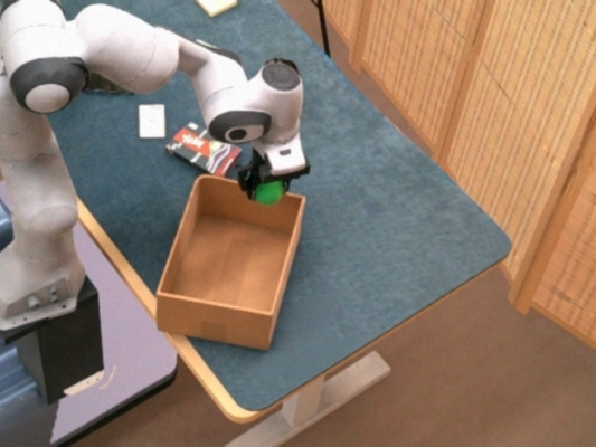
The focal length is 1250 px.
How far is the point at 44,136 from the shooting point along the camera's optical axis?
2096 millimetres

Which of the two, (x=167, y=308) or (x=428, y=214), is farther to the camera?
(x=428, y=214)

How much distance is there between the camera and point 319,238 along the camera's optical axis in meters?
2.630

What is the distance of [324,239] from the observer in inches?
103.53

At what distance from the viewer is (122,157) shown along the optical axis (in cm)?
270.9

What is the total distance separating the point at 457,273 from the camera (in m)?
2.610

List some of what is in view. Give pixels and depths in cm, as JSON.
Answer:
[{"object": "brown box", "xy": [255, 253], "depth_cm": 258.9}, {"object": "white rounded rectangular slab", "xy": [151, 130], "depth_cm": 275.5}]

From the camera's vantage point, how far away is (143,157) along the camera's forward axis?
271.4 centimetres

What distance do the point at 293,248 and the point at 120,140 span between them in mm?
481

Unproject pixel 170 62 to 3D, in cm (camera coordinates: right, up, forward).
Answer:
(-20.6, 26.1, 202.8)

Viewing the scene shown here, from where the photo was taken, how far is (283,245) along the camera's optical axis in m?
2.607

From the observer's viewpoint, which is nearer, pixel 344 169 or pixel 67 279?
pixel 67 279

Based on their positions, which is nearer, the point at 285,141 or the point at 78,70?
the point at 78,70

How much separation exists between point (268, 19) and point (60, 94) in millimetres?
1158

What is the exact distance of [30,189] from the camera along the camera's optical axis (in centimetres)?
214.9

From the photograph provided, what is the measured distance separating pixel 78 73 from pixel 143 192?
758 millimetres

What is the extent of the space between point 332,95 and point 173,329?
725mm

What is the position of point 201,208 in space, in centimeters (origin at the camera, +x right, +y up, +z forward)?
(-20.0, 3.1, 260.9)
